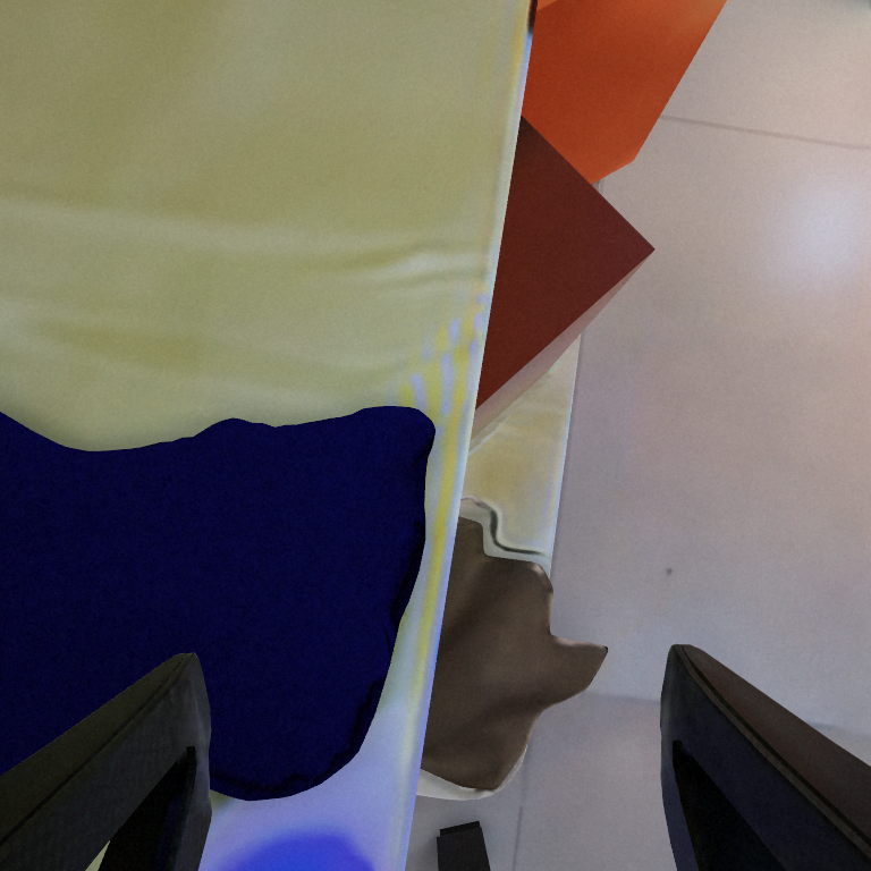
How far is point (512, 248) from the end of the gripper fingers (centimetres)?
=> approx 25.0cm
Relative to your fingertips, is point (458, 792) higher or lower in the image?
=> Point (458, 792) is lower in the image.
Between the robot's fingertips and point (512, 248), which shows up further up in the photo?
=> In the photo, point (512, 248) appears further up.
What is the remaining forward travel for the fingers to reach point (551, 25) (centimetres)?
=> 32.5cm.
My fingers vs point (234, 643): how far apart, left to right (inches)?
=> 2.1in to the left.
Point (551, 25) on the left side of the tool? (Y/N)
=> N.
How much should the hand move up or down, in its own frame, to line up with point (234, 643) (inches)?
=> Move 2.4in down.
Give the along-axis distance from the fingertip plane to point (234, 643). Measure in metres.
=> About 0.078m, forward only.
